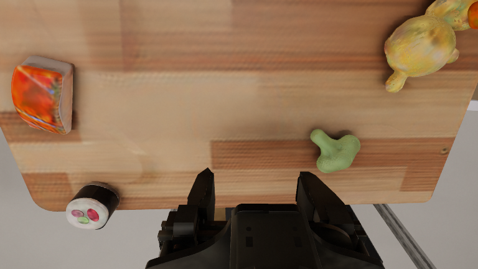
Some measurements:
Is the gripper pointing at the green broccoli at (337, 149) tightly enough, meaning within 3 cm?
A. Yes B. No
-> B.
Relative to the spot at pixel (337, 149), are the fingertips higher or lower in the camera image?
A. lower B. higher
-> A.
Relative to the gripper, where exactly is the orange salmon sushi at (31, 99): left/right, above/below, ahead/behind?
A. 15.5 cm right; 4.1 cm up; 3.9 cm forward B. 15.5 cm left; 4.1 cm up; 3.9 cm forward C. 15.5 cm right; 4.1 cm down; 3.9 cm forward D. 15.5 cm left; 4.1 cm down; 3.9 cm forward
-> B.
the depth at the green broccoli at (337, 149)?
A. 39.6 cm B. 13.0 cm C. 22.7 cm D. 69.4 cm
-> C.
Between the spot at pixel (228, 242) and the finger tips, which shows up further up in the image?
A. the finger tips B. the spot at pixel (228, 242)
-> A.
